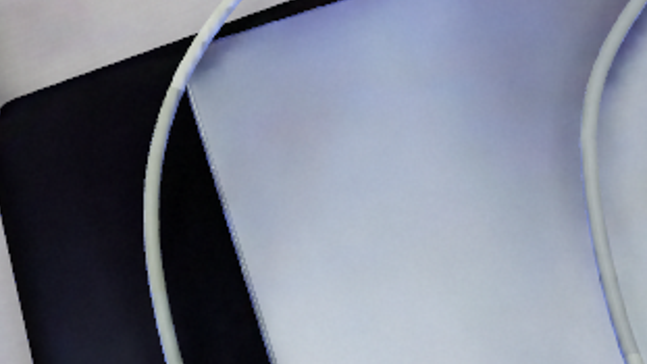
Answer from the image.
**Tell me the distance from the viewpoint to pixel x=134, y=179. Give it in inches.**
12.0 in

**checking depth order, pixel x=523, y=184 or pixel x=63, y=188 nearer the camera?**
Pixel x=523, y=184

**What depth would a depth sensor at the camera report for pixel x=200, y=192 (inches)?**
11.8 in

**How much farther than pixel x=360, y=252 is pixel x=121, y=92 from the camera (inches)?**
2.4 in

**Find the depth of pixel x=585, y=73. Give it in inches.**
10.9 in

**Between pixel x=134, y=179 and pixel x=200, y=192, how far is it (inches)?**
0.7 in

